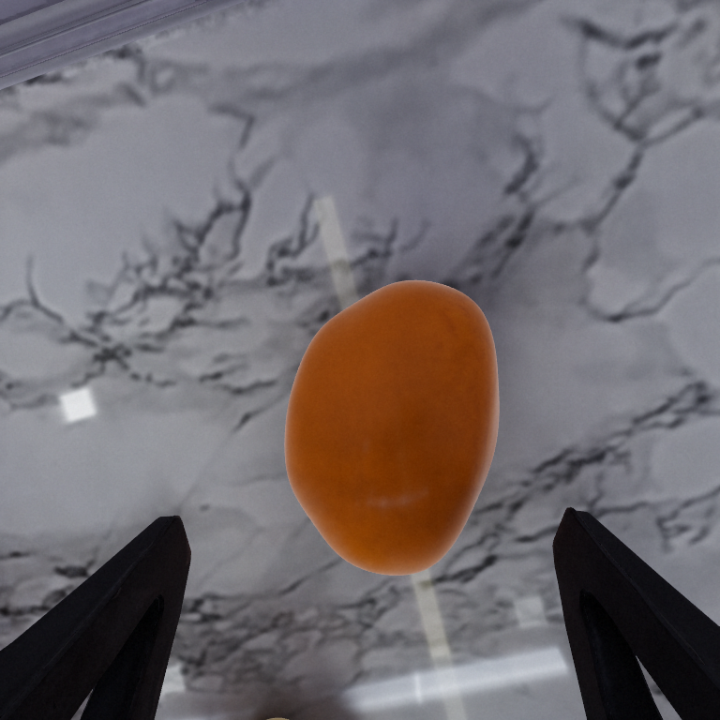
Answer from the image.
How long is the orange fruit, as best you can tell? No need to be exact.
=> approximately 0.07 meters
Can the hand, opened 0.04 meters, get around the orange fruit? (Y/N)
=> N
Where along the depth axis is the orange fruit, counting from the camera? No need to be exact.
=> approximately 0.10 meters
